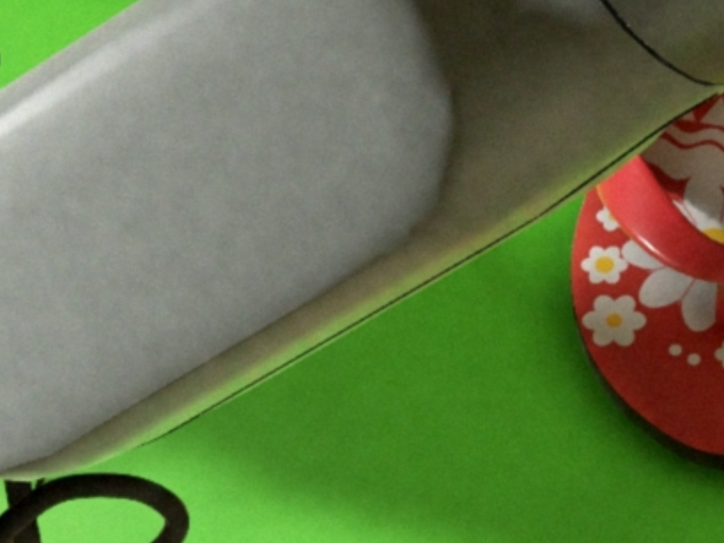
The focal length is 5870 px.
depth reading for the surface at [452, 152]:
110 cm.
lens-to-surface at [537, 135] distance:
111 cm.
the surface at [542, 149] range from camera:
111 cm.
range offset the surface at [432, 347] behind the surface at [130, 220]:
39 cm.
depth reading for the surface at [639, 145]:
114 cm.
